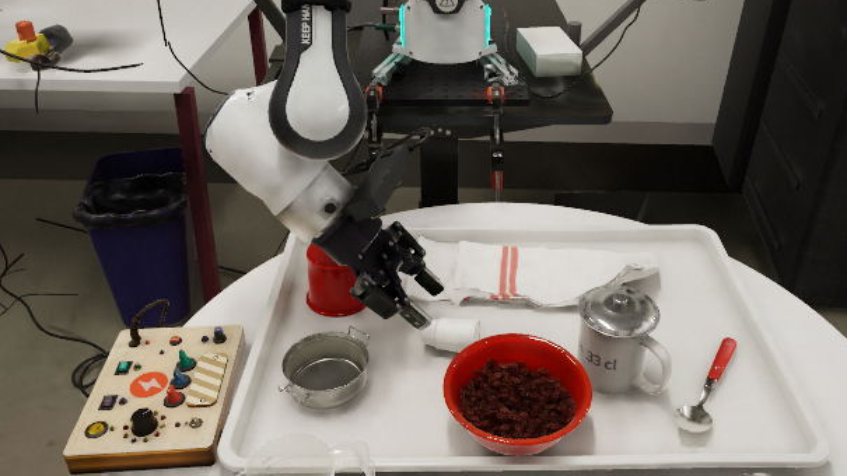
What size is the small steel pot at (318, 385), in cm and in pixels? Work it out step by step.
True size ≈ 10.0 cm
Opposite edges: (281, 364), (366, 370)
Size in pixels = √((366 - 281)² + (370 - 364)²) = 85 px
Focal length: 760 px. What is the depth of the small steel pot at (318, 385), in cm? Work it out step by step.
Distance = focal length × true size / size in pixels = 760 × 10.0 / 85 = 89.4 cm
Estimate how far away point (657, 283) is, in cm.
108.4
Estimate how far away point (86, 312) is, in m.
2.122
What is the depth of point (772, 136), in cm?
243.7
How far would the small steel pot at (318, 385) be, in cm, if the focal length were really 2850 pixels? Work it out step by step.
Distance = focal length × true size / size in pixels = 2850 × 10.0 / 85 = 335.3 cm
